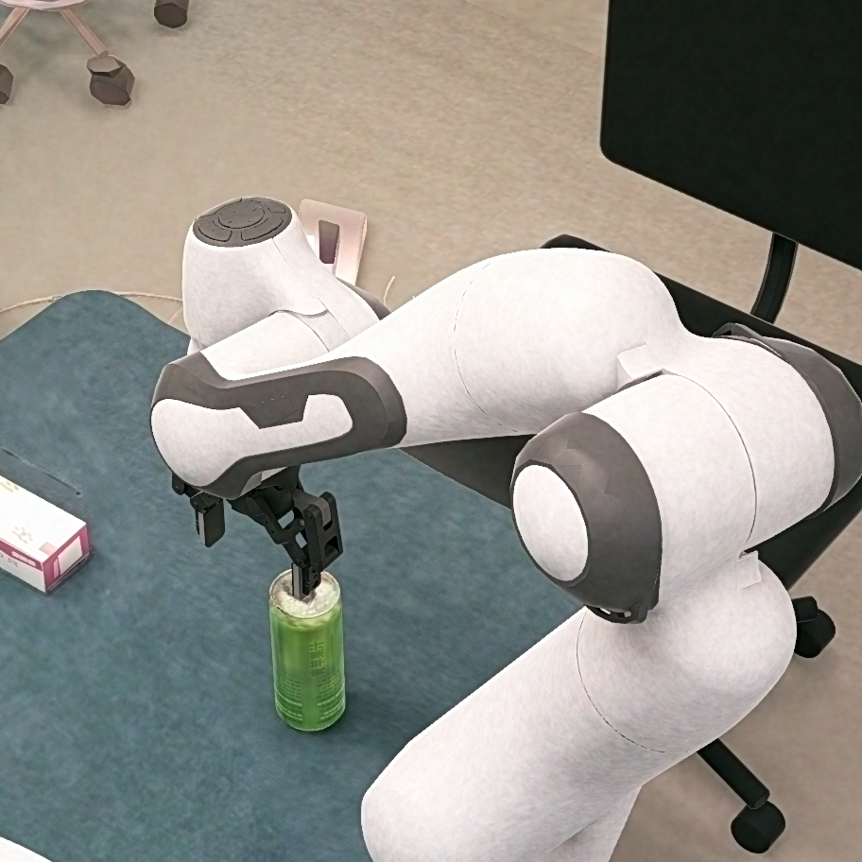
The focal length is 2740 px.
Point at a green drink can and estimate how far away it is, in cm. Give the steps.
Pixel: (303, 664)
Endpoints: (272, 651), (342, 648)
Size in the image = √((342 - 272)² + (651 - 648)²) = 70 px
True size ≈ 5.7 cm
Distance = focal length × true size / size in the image = 2740 × 5.7 / 70 = 223.1 cm
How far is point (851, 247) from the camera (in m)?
2.97
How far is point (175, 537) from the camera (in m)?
2.43
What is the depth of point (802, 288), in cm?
386.1
